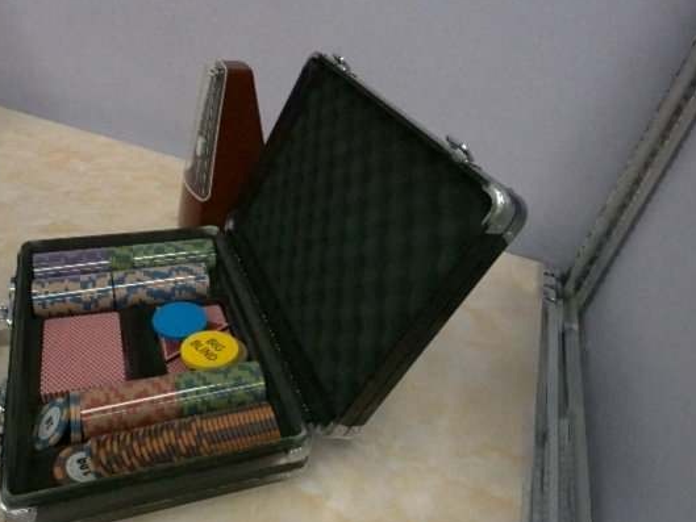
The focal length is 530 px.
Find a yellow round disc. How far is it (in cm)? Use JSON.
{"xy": [224, 354], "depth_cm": 45.3}
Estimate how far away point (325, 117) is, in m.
0.491
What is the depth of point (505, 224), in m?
0.299
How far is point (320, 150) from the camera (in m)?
0.489
